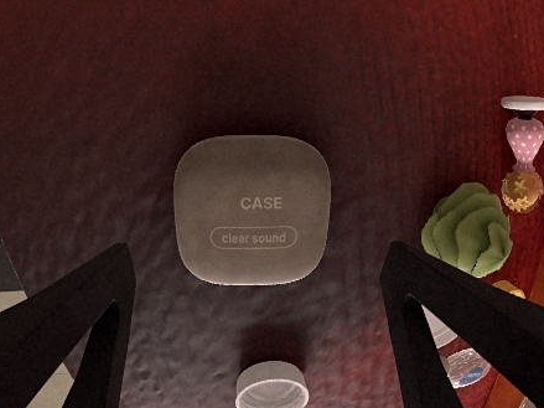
### Is the surface at (466, 227) within a radius of 40 millimetres around the gripper fingertips?
no

### With a tolerance of 50 millimetres, is the gripper pointed at the pink polka-dot ornament at (523, 194)?
no

### sideways offset the white bottle cap at (268, 392) vs gripper
10 millimetres right

### Along the approach direction, how far must the gripper still advance to reach the white bottle cap at (268, 392)?
roughly 14 millimetres

### Starting from the current fingertip position, how should the arm move in the gripper frame to reach the small rounded case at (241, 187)?
5 millimetres left / 11 millimetres up / 19 millimetres forward

### left or right to line up w/ the green swirled ornament at (455, 225)?
right

### how far is the white bottle cap at (268, 392) off the gripper line vertically in the hand cam
106 millimetres down

